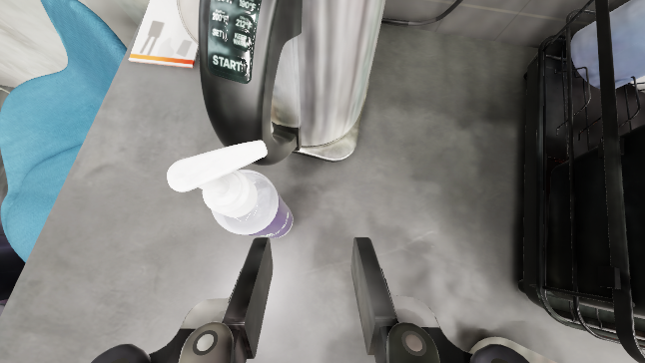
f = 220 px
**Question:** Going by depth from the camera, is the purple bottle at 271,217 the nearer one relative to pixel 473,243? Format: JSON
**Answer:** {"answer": true}

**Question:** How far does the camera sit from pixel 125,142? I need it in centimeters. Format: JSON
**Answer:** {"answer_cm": 31.4}

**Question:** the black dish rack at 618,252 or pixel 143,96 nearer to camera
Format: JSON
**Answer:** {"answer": "black dish rack at 618,252"}

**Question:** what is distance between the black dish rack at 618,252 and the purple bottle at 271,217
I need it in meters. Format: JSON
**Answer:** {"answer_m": 0.269}

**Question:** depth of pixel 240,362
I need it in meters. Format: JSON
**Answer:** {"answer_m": 0.061}

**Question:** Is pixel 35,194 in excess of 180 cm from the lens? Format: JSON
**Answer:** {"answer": false}

